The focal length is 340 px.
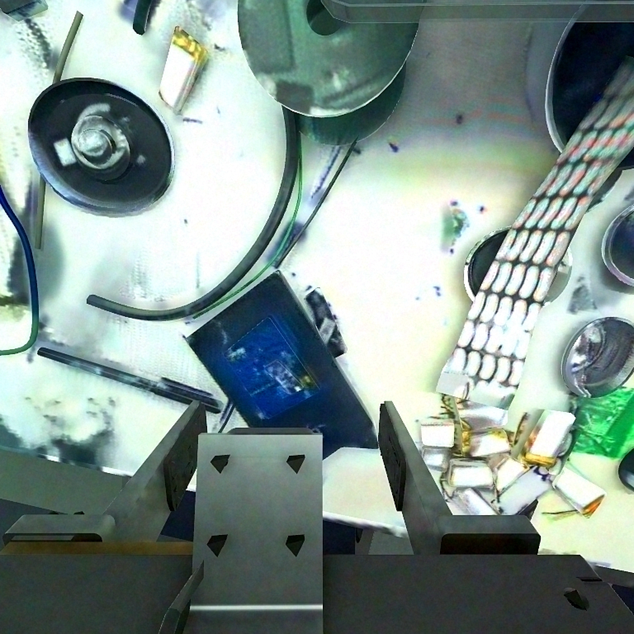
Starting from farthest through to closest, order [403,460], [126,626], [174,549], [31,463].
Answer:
[31,463] > [403,460] > [174,549] > [126,626]

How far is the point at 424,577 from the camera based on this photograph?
7.8cm

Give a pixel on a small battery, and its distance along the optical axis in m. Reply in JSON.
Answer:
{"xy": [580, 490], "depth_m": 0.250}

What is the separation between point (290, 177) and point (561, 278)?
7.17 inches

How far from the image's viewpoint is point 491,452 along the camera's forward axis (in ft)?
0.81

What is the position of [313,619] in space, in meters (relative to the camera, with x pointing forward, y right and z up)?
(0.068, -0.001, -0.060)

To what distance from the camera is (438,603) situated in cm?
7.2

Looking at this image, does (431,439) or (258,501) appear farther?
(431,439)

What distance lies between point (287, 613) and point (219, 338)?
0.627 ft

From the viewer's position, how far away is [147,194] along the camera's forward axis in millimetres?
234

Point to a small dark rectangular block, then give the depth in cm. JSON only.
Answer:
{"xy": [315, 299], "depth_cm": 23.6}

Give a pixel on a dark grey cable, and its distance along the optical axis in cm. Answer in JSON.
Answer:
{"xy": [261, 240], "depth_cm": 22.6}

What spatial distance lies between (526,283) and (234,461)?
0.685 ft

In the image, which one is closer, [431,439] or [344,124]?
[344,124]

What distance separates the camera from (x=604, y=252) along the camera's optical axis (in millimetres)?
204

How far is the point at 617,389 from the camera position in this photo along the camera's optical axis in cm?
22.7

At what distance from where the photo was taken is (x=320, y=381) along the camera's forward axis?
244 millimetres

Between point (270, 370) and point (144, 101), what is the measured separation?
0.19 meters

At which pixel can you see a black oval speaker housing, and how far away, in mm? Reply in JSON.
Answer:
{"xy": [100, 171], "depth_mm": 225}

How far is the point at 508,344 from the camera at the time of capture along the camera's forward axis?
22.1cm

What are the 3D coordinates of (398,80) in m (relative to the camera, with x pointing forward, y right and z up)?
(0.200, 0.048, 0.139)
